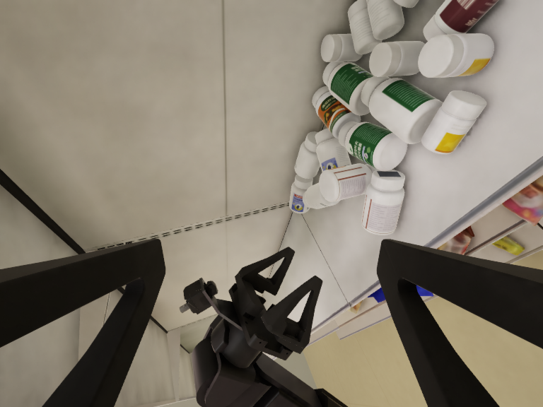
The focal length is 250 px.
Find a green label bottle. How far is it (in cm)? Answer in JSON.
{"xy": [399, 95], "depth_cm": 27.1}
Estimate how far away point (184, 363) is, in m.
1.593
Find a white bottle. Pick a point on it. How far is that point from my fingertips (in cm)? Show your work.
Where the fingertips would meet: at (271, 255), depth ≈ 9.1 cm
White bottle: at (356, 181), depth ≈ 35.4 cm
Ahead = object depth − fingertip depth = 35.4 − 9.1 = 26.3 cm
Right of the fingertips ≈ 11.9 cm
Down from the fingertips ≈ -4.9 cm
Straight-line distance = √(ahead² + right² + down²) = √(26.3² + 11.9² + (-4.9)²) = 29.3 cm
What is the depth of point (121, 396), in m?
0.559
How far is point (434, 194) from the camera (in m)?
0.303
